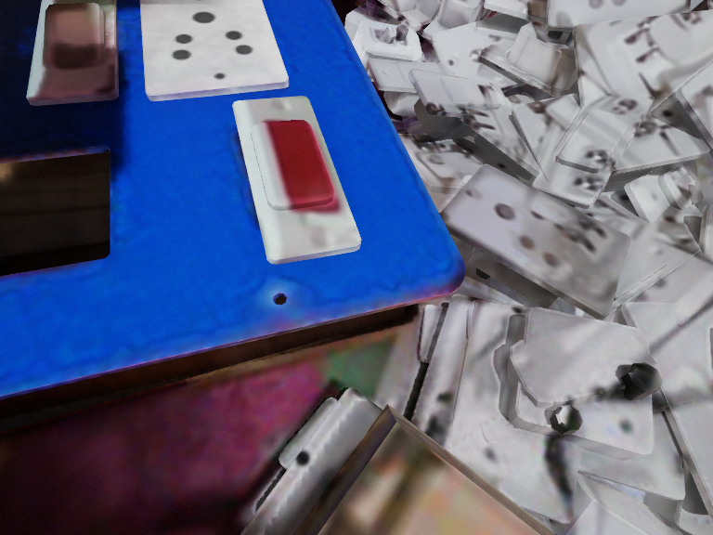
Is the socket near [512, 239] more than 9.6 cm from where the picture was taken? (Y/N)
Y
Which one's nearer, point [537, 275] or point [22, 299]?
Point [22, 299]
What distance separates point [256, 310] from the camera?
8.5 cm
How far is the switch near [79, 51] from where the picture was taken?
11.8 cm
